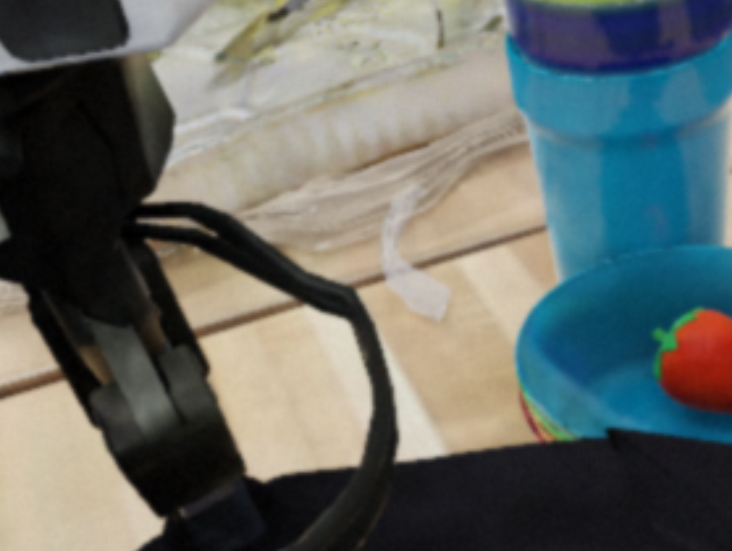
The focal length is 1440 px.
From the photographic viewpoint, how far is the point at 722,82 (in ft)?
1.79

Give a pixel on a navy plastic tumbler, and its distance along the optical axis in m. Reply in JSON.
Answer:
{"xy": [596, 30], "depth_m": 0.522}

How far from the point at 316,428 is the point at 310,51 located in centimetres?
38.0

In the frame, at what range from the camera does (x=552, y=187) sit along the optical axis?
1.918 ft

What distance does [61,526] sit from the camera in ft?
1.97

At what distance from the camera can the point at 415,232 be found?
74.4 cm

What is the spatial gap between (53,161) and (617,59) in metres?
0.27

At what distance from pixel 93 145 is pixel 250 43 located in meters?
0.66

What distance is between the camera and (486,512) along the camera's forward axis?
0.44 m

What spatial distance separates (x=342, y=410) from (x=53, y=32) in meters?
0.38

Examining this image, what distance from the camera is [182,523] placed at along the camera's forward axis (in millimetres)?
412

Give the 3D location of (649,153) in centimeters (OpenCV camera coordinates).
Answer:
(10.5, -4.6, 55.2)

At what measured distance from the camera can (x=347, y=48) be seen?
0.94 m

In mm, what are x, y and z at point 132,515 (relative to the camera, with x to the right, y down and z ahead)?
(-97, 100, 600)

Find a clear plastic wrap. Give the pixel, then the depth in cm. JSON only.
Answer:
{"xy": [337, 208], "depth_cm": 74.7}

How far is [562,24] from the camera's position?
0.53 metres
